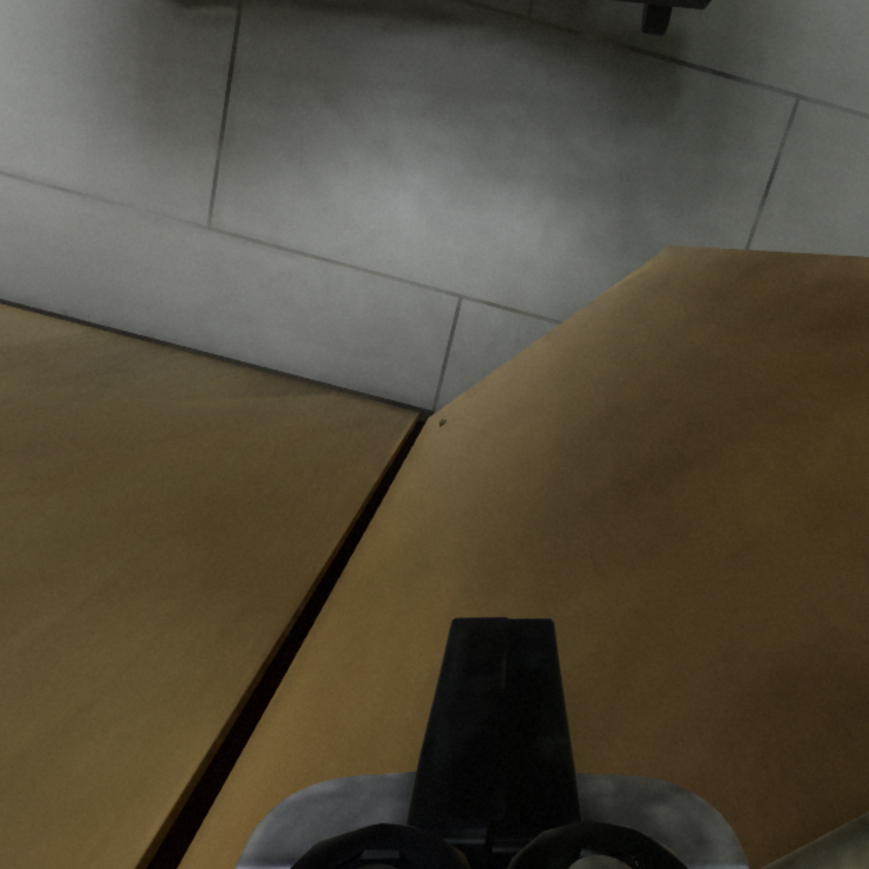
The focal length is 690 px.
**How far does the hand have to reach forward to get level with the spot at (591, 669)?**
7.2 centimeters or so.

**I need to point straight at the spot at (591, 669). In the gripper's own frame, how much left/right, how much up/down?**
The gripper should go 2.0 centimeters right and 3.4 centimeters down.

